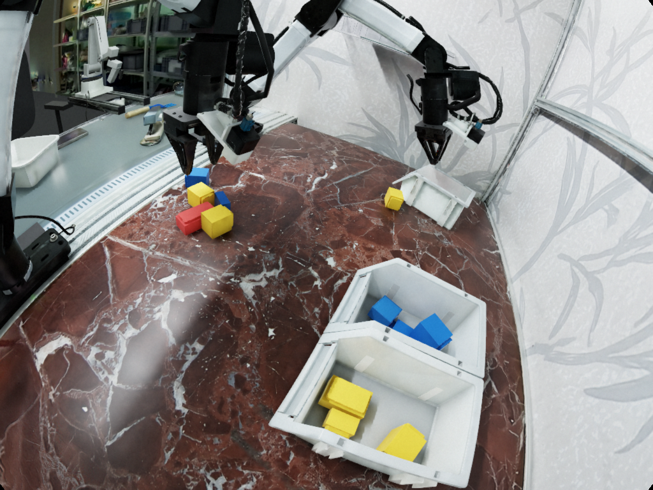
relative depth the spot at 273,153 wrt the white storage bin at 396,372 - 39 centimeters
nearer the camera, the red long toy brick at 192,222 or the spot at 263,225 - the red long toy brick at 192,222
the spot at 411,90 depth value - 51 centimeters
